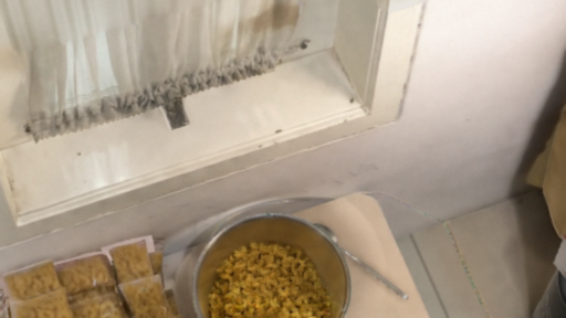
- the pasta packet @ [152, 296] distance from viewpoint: 2.15 metres
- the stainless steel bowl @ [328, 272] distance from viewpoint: 2.25 metres
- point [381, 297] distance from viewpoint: 2.30 metres
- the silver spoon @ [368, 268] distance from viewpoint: 2.31 metres
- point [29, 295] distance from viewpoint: 2.14 metres
